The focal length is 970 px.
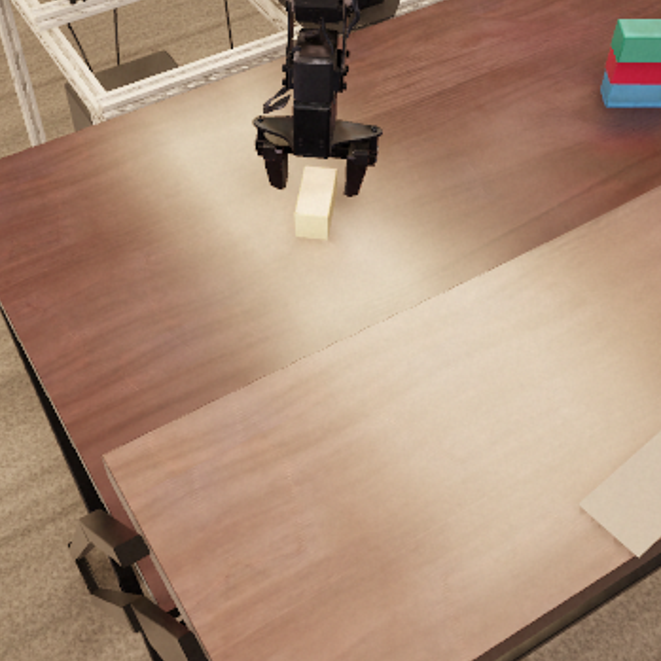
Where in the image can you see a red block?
(620,71)

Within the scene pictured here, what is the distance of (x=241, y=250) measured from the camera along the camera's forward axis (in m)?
0.813

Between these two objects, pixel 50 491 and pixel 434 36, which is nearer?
pixel 434 36

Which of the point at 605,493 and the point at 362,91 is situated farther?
the point at 362,91

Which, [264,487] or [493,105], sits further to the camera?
[493,105]

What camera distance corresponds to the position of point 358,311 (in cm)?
77.4

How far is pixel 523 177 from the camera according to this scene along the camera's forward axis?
0.876 m

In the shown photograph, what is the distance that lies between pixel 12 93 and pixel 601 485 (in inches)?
72.99

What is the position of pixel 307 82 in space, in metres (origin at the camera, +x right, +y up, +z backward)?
(-0.016, 0.178, -0.690)

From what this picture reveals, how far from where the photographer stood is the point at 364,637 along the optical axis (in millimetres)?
479

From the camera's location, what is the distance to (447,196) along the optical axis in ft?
2.819

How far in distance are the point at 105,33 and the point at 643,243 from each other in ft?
6.042

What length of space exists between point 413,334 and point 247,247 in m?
0.260

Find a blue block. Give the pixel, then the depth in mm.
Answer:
(637, 99), 933 mm

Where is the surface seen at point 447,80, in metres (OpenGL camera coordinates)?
(0.117, 0.249, -0.963)

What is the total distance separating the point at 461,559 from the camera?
0.506 m

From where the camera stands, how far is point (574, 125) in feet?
3.026

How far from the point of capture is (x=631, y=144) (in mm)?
906

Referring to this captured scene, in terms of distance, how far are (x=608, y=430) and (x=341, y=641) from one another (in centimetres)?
19.7
